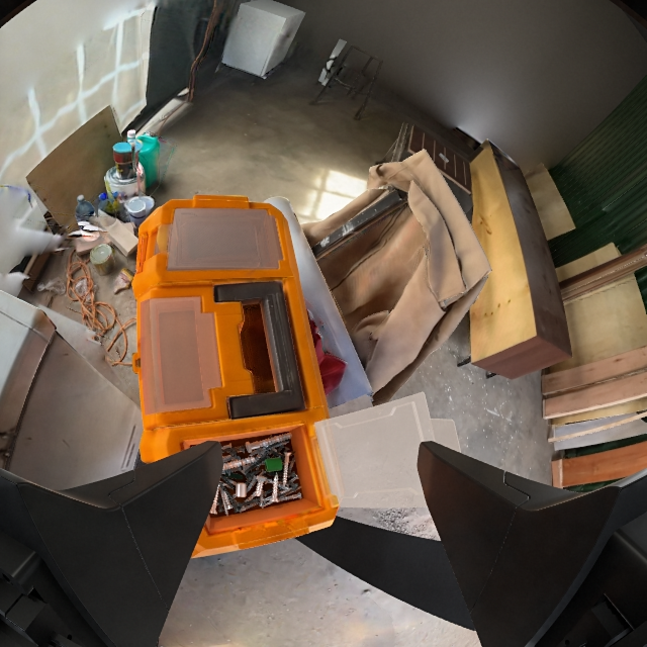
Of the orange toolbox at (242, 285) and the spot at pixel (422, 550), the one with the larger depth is the spot at pixel (422, 550).
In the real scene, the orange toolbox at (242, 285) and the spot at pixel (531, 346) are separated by 135.1 cm, point to point.
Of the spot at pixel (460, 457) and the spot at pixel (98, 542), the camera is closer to the spot at pixel (98, 542).
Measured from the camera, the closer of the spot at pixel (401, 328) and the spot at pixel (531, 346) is the spot at pixel (401, 328).
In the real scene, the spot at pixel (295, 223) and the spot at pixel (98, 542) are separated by 60.2 cm, point to point.
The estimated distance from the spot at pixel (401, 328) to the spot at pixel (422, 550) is 44.0 cm.
